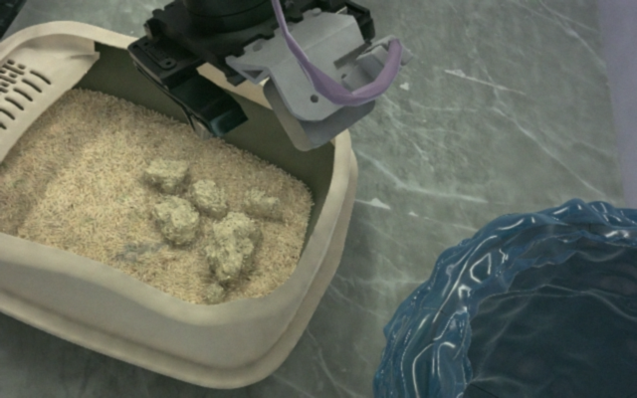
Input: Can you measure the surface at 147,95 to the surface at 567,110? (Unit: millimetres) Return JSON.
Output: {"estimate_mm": 504}
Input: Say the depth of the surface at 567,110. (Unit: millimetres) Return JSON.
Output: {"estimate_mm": 836}
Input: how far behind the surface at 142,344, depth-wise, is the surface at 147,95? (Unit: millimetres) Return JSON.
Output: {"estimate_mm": 186}
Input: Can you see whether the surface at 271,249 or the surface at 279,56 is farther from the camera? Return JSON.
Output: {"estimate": "surface at 271,249"}
